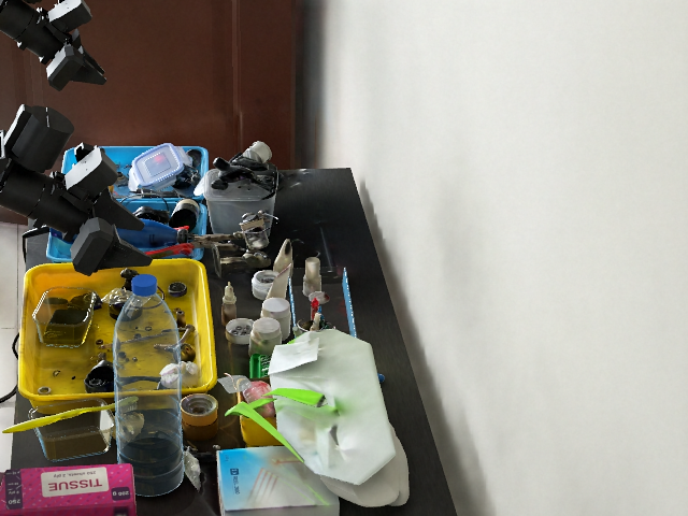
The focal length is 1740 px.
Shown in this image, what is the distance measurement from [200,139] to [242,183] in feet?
2.362

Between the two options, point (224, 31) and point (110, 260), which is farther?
point (224, 31)

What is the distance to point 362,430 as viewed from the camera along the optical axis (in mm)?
2295

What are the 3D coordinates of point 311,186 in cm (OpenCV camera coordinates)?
(-5.8, -12.6, 306.5)

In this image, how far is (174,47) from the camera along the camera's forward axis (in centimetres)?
350.4

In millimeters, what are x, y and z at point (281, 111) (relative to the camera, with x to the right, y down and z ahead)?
(-127, -295, 3514)

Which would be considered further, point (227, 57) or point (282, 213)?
point (227, 57)

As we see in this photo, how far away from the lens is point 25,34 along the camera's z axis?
104.34 inches

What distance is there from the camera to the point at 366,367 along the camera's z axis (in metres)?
2.404

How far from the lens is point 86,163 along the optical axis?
2121mm

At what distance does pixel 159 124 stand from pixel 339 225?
30.79 inches

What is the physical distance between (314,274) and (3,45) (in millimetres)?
1181

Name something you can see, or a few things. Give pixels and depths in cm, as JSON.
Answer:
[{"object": "clear plastic box", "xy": [56, 305], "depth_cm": 266.8}, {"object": "black fishing reel", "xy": [256, 153], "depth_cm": 289.9}, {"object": "clear lidded box", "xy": [167, 158], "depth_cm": 302.9}]

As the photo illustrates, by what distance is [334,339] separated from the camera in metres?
2.470

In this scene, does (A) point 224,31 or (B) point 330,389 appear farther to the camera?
(A) point 224,31

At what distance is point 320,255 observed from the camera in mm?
2859

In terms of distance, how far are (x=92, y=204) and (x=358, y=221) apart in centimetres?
90.6

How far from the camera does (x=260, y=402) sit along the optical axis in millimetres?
2368
